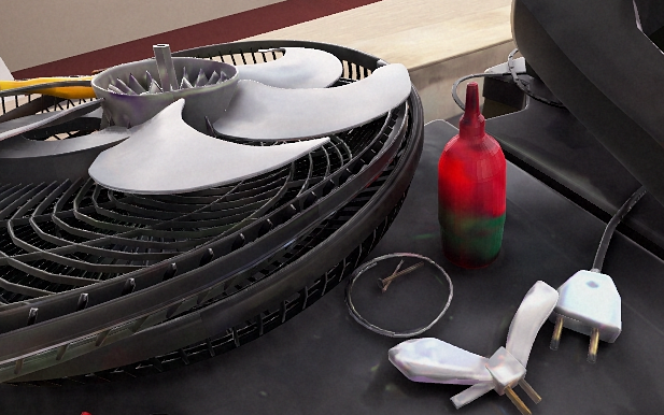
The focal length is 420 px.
- deeper object, the black fan grille at pixel column 70, row 316 vs the white power plug at pixel column 593, row 289: The white power plug
- distance from camera to the fan blades at pixel column 175, row 133: 26.0 cm
- distance camera to the point at column 504, row 235: 32.2 cm
- the point at column 363, row 287 distance to camera: 29.8 cm
